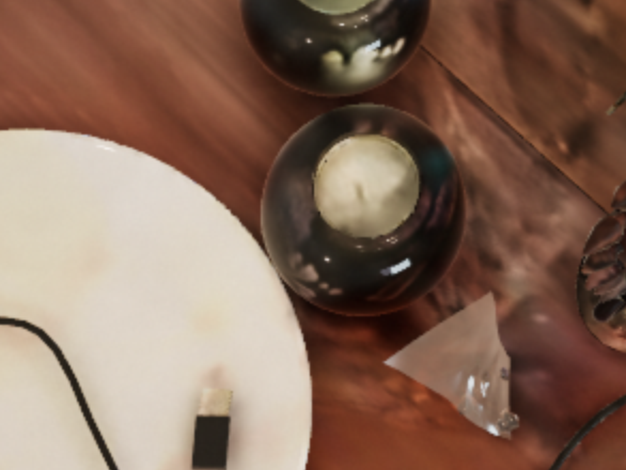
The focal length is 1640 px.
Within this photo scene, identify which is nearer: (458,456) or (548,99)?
(458,456)

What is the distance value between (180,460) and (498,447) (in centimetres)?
12.2

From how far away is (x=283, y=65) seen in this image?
642 millimetres

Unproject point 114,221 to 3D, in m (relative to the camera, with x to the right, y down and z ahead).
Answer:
(-0.077, -0.005, 0.641)

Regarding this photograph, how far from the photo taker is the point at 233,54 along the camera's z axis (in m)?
0.683

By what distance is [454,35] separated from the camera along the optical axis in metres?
0.686

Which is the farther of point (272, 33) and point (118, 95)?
point (118, 95)

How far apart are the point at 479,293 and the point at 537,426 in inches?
2.27

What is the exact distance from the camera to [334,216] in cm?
60.2

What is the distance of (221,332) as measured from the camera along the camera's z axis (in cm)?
62.8

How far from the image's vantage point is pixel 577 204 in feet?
2.167

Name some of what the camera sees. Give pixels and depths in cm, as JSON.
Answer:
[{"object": "dark candle holder", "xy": [377, 206], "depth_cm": 60.3}, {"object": "small translucent triangle", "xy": [443, 355], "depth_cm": 58.9}]

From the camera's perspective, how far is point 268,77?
679mm

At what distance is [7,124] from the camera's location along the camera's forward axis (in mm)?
672

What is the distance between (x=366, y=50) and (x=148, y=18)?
0.354 ft

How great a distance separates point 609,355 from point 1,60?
276mm

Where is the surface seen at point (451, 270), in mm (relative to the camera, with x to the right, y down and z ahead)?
(55, 14, 651)
